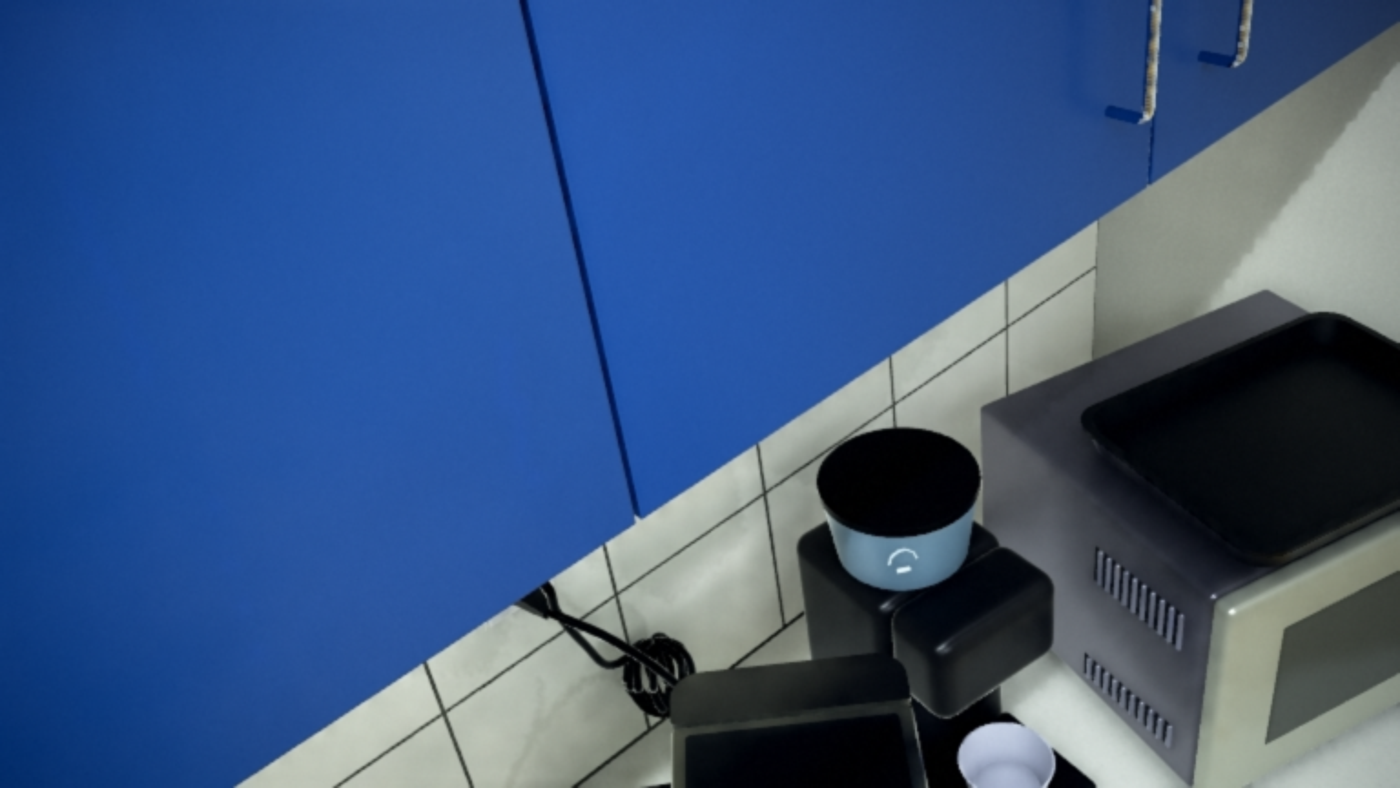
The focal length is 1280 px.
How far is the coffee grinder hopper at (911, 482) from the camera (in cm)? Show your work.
Actual size ≈ 14.2 cm
Edges: (816, 482), (980, 482)
Size in pixels = 980 − 816 = 164 px
Depth = focal length × actual size / size in pixels = 1280 × 14.2 / 164 = 110.8 cm
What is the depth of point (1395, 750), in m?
1.235
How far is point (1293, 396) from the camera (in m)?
1.266
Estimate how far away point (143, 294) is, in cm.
48.0
